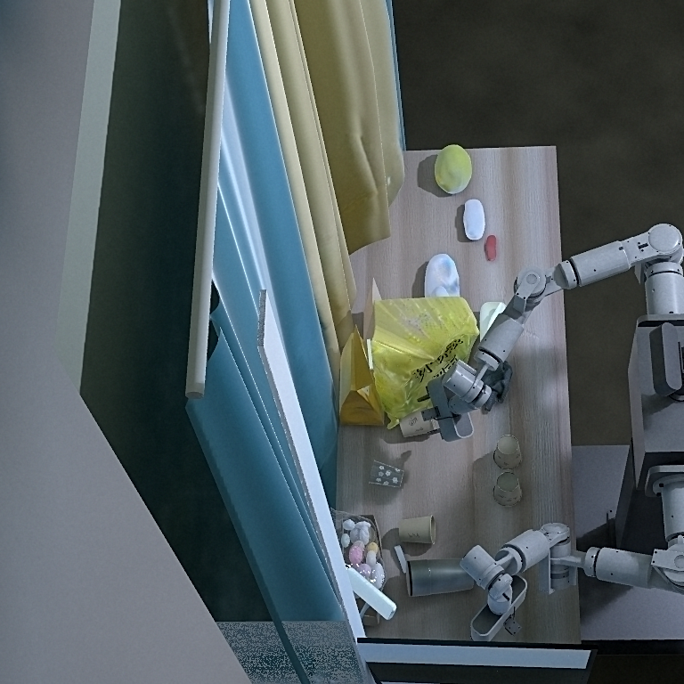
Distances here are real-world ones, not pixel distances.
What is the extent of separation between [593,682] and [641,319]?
1371 mm

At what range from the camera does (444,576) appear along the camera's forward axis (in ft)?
12.068

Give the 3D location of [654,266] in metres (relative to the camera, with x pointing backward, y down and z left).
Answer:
(-3.540, -0.175, -0.728)

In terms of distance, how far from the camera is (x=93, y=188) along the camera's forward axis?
2073 millimetres

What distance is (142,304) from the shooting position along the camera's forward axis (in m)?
2.364

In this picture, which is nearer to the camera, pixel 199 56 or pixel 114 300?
pixel 114 300

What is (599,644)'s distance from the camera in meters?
4.269

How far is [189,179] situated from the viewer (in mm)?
2769

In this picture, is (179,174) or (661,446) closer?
(179,174)

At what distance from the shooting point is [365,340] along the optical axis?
4.035 meters

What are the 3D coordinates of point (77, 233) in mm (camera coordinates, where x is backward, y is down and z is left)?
(-1985, -141, 346)

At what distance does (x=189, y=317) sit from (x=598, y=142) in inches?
108.08

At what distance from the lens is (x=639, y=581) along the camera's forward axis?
332.0 centimetres

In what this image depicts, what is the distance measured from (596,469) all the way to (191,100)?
6.562 feet

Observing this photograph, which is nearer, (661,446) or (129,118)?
(129,118)

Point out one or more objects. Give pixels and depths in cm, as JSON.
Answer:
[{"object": "white oval block", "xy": [472, 226], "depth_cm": 414.9}, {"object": "golden-yellow pouch", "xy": [357, 392], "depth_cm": 377.9}, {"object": "metallic tumbler", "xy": [425, 583], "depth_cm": 367.4}, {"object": "paper cup", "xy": [416, 530], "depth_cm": 375.7}]

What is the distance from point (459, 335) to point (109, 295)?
5.860 ft

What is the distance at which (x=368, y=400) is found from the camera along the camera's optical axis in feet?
12.591
